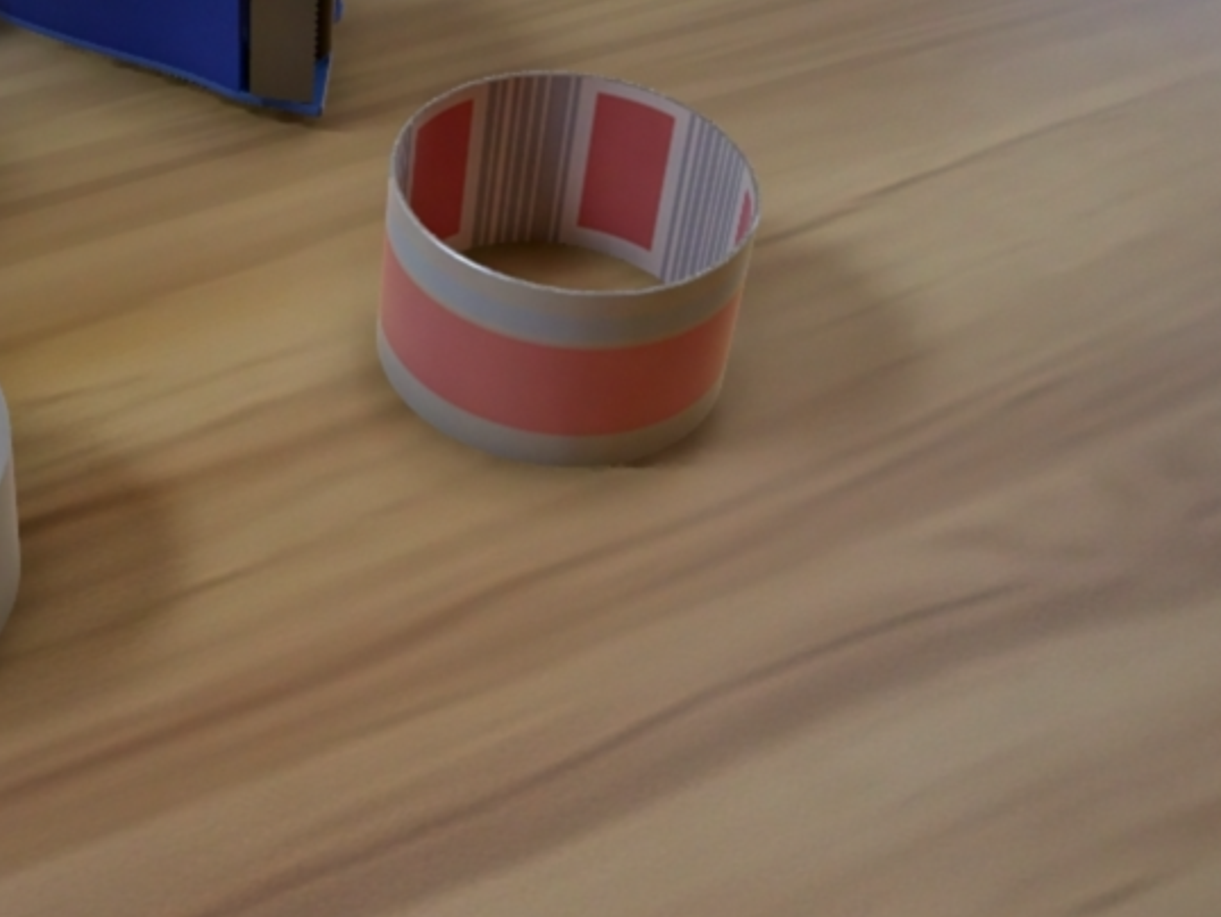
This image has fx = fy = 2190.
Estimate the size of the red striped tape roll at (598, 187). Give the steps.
Actual span: about 7.5 cm
Edge pixels: (383, 254), (744, 284)
Apparent span = sqrt((744 - 383)^2 + (284 - 254)^2) = 362 px
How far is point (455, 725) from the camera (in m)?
0.412
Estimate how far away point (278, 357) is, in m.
0.487
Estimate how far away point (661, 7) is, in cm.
60.0
